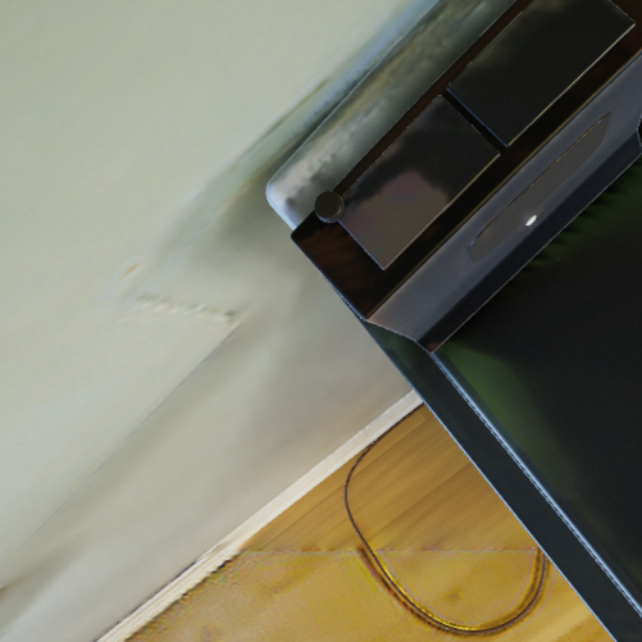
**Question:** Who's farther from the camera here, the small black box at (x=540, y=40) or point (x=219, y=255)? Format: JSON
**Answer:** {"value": "point (x=219, y=255)"}

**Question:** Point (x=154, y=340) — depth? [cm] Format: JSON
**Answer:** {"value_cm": 29.9}

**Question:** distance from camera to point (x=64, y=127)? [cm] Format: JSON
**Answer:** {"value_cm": 15.8}

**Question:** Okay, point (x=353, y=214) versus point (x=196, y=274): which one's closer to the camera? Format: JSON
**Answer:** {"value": "point (x=353, y=214)"}

